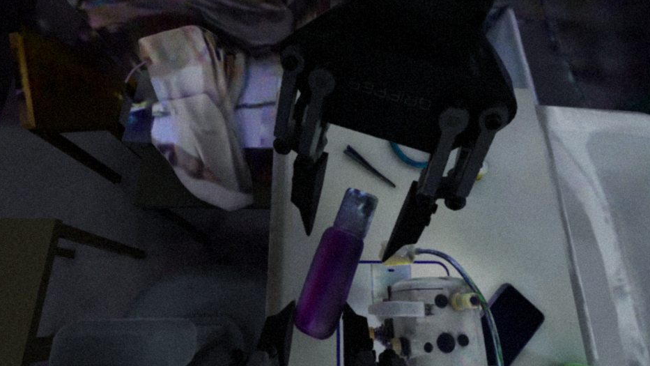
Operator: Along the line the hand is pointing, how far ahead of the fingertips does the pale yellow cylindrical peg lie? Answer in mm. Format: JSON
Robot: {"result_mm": 72}
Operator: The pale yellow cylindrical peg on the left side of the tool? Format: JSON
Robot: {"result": false}
